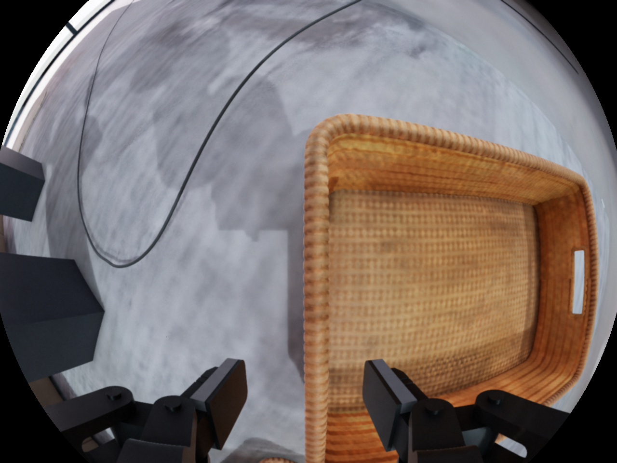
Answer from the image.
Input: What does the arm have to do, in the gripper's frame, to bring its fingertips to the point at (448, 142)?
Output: 0.103 m to the right; 0.134 m up; 0.033 m forward
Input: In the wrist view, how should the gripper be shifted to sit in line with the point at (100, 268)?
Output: 0.340 m to the left; 0.026 m up
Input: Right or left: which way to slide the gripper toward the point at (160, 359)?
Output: left
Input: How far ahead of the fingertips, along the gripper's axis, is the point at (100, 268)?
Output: 0.166 m
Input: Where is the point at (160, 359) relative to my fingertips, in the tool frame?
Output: 0.208 m to the left; 0.095 m down; 0.163 m forward
